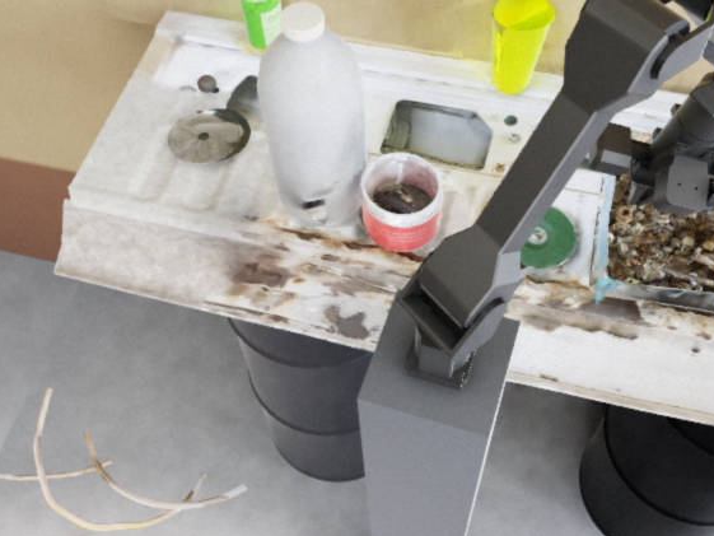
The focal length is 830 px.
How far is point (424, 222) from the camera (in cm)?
101.2
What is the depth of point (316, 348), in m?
1.39
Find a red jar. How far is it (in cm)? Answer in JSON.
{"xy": [393, 210], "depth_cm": 107.2}
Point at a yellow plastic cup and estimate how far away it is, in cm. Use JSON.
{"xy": [519, 17], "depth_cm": 113.9}
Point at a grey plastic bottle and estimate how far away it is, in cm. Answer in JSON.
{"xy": [334, 139], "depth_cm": 94.7}
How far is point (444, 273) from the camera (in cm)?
75.5
